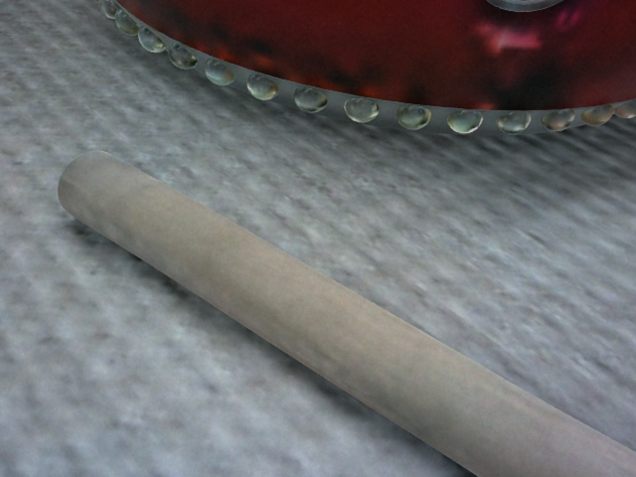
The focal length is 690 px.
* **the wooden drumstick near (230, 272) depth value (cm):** 12
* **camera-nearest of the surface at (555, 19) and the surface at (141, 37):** surface at (555, 19)
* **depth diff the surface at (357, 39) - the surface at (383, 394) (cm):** 6
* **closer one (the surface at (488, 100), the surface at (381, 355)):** surface at (381, 355)
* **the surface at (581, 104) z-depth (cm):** 19
